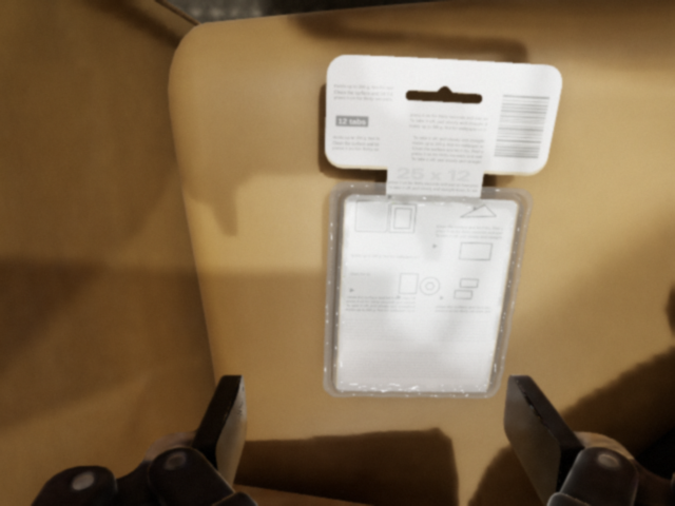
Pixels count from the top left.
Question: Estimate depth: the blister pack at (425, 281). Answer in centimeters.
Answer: 22.0 centimeters.

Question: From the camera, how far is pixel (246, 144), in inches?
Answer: 8.5 inches.

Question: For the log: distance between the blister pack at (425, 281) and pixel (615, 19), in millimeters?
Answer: 155 millimeters.

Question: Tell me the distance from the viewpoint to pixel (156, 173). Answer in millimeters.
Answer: 221 millimeters.

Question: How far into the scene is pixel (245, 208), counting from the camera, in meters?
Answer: 0.226 meters.

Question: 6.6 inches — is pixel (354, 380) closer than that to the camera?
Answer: Nope.

